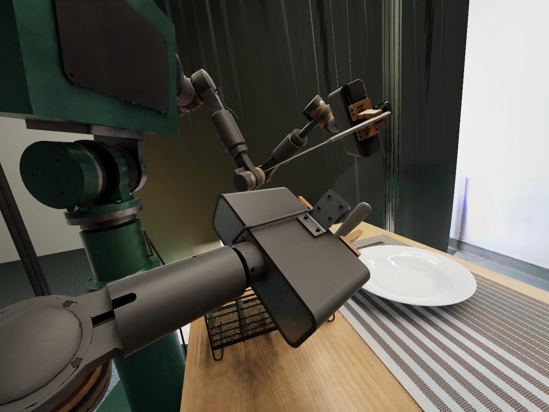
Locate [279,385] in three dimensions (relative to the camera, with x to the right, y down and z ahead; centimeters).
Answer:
(0.7, 22.5, 27.1)

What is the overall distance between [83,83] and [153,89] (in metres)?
0.157

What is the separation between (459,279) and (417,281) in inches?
2.51

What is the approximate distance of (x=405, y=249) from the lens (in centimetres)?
49.3

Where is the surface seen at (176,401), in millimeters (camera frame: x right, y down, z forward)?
(-229, 459, 506)

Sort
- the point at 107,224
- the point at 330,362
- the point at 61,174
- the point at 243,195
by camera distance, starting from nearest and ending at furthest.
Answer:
the point at 243,195 < the point at 330,362 < the point at 61,174 < the point at 107,224

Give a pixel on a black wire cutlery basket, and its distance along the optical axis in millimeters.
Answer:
(237, 340), 307 millimeters

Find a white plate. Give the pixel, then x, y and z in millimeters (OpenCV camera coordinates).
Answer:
(423, 283), at (285, 148, 411)

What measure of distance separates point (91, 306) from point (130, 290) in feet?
0.072

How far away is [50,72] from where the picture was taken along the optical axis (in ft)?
0.829

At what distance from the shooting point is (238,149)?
724 millimetres

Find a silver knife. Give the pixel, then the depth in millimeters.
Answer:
(369,122), 341 millimeters

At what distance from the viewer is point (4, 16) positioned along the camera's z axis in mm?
218

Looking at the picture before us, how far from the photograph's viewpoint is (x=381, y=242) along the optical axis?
0.605 m

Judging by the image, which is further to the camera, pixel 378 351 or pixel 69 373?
pixel 378 351

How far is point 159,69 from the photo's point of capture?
442 millimetres

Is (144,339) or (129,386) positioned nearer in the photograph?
(144,339)

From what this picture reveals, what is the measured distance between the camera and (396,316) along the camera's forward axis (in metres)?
0.353

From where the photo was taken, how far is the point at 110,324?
0.379ft

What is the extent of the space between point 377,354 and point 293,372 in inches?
4.58
